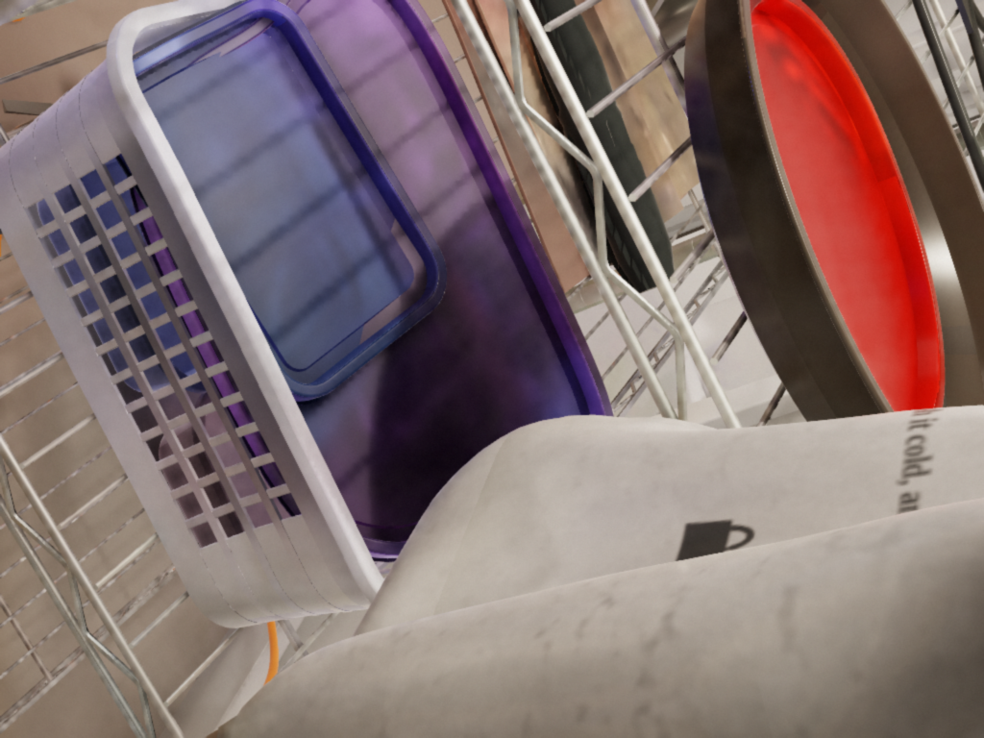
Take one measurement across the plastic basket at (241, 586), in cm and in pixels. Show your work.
Actual size ≈ 25.4 cm
Edges: (106, 57), (258, 624)
Apparent size = √((258 - 106)² + (624 - 57)²) = 587 px
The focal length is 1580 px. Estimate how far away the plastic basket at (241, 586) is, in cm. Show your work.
Depth = focal length × actual size / apparent size = 1580 × 25.4 / 587 = 68.4 cm
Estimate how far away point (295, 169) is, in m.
0.701
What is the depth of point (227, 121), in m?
0.684
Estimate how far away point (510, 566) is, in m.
0.437
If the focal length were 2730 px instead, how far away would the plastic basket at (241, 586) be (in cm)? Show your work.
Depth = focal length × actual size / apparent size = 2730 × 25.4 / 587 = 118.1 cm
